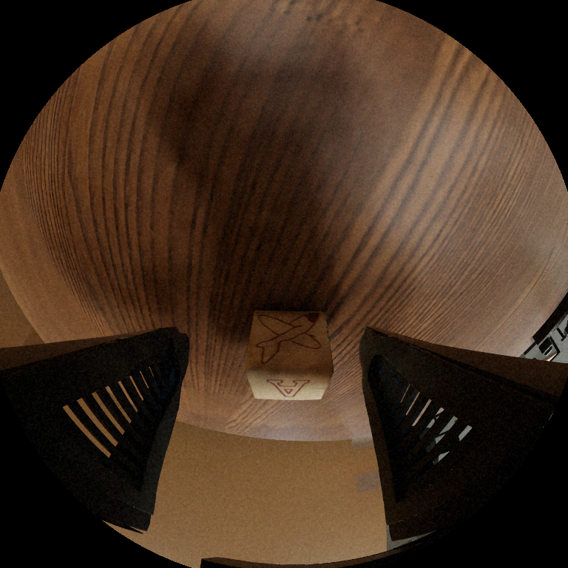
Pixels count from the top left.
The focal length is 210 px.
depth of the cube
6.4 centimetres

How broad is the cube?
3.0 centimetres

